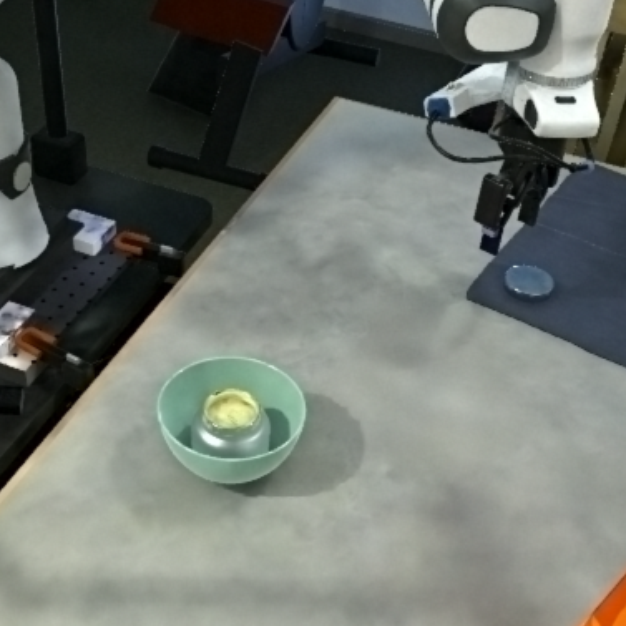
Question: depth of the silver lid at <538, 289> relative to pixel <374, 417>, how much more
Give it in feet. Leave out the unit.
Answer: 0.6

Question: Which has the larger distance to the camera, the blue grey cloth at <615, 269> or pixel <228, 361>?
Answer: blue grey cloth at <615, 269>

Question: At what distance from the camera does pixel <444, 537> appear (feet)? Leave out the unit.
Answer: 3.3

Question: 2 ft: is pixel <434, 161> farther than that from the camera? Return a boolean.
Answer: True

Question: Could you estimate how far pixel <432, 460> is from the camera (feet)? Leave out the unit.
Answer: 3.5

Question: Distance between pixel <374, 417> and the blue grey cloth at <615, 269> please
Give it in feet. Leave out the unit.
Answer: 1.5

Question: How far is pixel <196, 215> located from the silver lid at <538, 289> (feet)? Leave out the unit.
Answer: 1.6

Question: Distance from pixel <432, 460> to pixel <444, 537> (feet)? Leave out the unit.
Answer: 0.3

